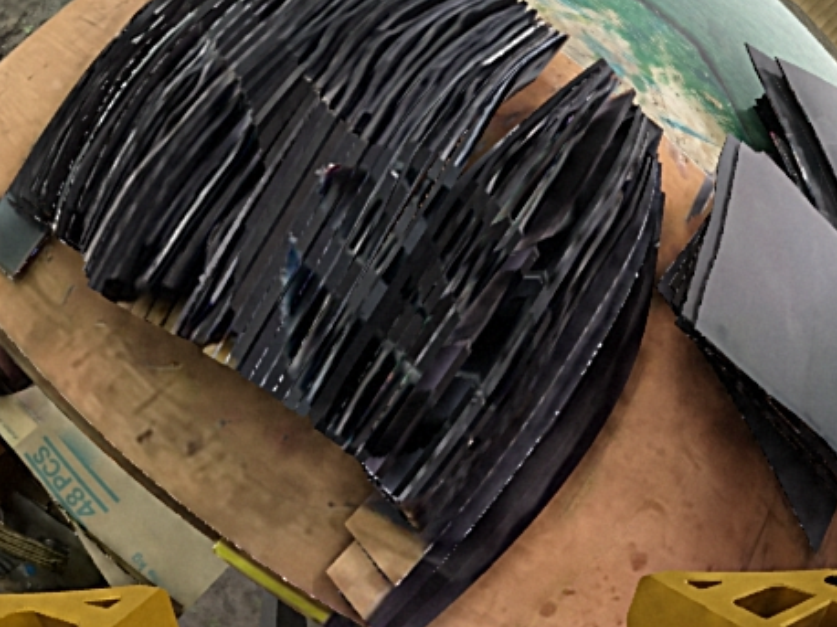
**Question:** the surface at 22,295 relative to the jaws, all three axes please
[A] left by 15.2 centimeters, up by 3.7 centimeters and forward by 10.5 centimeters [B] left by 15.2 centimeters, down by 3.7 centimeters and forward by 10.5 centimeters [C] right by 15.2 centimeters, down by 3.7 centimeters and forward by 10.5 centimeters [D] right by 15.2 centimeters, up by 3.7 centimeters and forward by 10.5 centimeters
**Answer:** A

